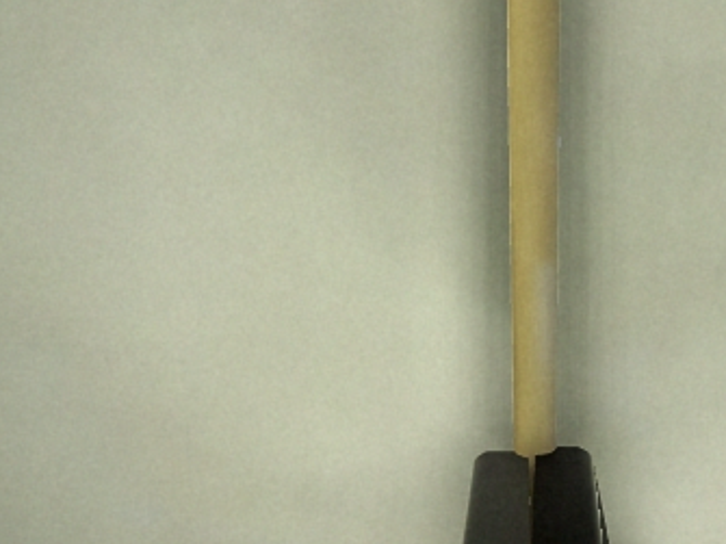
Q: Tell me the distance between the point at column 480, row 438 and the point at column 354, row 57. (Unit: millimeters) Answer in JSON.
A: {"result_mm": 51}
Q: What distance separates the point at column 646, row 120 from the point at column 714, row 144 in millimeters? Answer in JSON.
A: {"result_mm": 9}
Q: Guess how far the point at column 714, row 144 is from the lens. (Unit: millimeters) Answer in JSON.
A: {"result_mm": 86}
